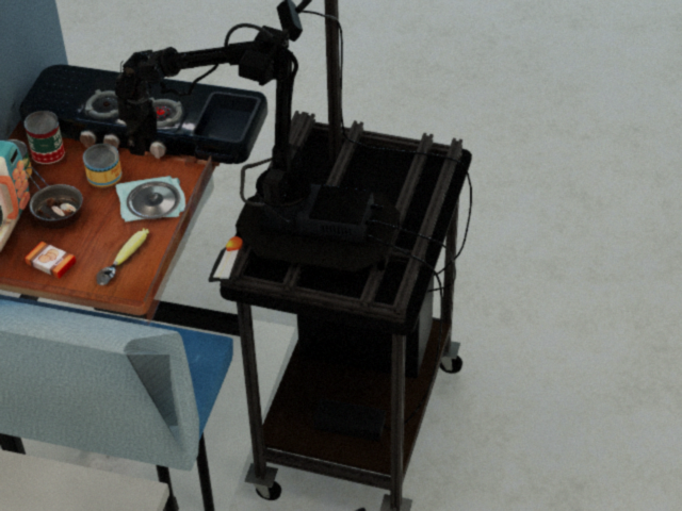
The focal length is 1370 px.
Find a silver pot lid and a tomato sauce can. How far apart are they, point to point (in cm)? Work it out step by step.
Silver pot lid: at (163, 204), depth ≈ 253.4 cm
Tomato sauce can: at (41, 146), depth ≈ 260.0 cm
Difference across the image ≈ 26.6 cm
Depth difference = 260.0 − 253.4 = 6.6 cm
Total distance = √(difference across the image² + depth difference²) = √(26.6² + 6.6²) = 27.4 cm
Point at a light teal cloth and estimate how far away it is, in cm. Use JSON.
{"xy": [127, 214], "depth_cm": 252.3}
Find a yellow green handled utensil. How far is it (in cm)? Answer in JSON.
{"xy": [131, 244], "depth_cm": 244.8}
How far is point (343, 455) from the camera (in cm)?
277.6
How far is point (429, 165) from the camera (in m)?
2.674
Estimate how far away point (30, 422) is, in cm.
246.1
